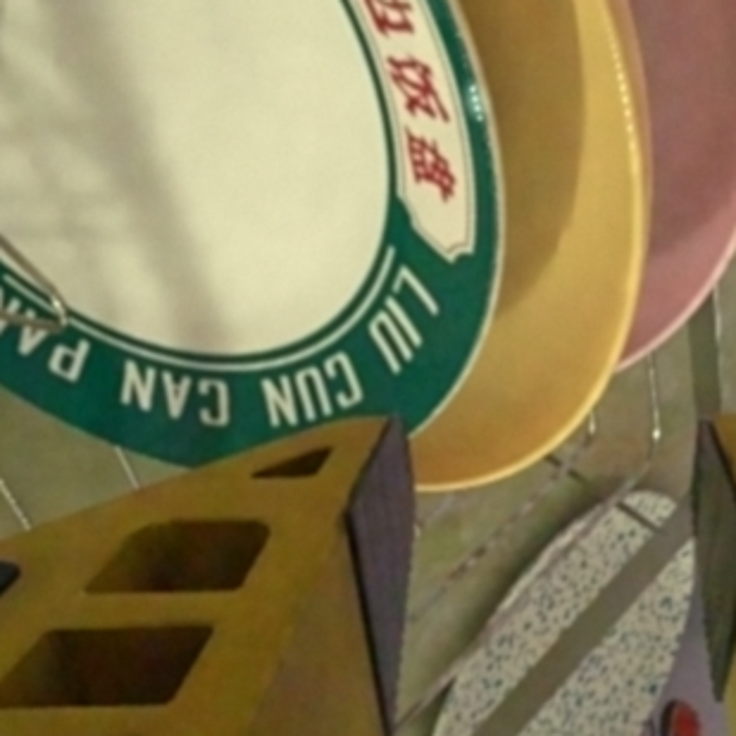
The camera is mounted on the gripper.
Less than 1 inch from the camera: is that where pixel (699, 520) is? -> No.
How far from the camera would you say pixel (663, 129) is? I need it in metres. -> Around 0.193 metres.
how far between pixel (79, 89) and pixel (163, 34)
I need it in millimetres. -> Around 27 millimetres.
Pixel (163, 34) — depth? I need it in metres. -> Around 0.179 metres.
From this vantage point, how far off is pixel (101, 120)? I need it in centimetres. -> Around 20.1 centimetres.
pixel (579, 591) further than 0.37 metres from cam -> Yes.
